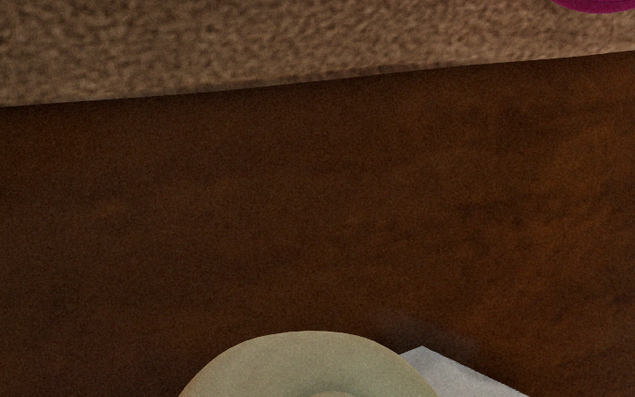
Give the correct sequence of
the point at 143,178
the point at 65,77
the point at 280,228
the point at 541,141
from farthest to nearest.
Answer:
the point at 541,141
the point at 280,228
the point at 143,178
the point at 65,77

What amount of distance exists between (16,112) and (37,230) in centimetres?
2.4

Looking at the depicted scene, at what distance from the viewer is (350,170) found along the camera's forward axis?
216 millimetres

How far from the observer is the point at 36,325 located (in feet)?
0.649

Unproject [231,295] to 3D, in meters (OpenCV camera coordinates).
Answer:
(-0.018, 0.020, 0.218)

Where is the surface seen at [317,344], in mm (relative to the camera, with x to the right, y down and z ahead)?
(0, 19, 138)

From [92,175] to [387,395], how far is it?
0.078 metres

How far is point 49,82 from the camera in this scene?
0.171m

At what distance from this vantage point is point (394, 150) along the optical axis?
21.9 cm

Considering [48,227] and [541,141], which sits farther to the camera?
[541,141]

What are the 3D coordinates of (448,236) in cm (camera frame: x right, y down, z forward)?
(3.0, 0.9, 24.1)

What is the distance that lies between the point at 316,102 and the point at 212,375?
0.078 meters

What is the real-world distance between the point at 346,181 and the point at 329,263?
0.065ft

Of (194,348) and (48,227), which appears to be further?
(194,348)

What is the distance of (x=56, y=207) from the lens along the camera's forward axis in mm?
187

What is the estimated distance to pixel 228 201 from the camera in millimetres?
205

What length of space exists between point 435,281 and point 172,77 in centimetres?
9.3

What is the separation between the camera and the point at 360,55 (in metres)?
0.197

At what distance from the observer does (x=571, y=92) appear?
0.236 meters

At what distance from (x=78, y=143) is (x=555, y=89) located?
107 mm

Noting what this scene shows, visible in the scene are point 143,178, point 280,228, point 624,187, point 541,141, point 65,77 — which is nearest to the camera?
point 65,77

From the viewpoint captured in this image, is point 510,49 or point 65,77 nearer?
point 65,77

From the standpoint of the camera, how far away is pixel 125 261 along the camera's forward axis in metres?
0.200
